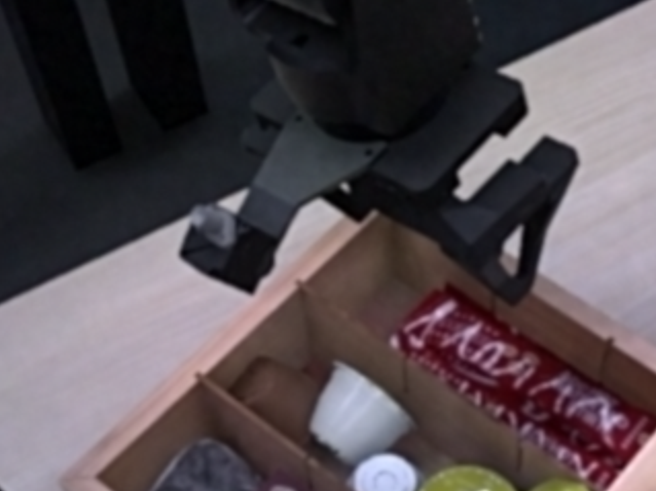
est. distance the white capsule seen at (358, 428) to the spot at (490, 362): 0.076 m.
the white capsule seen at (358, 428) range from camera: 0.618 m.
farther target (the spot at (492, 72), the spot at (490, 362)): The spot at (490, 362).
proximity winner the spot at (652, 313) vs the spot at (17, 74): The spot at (652, 313).
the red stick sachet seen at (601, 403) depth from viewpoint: 0.614 m.
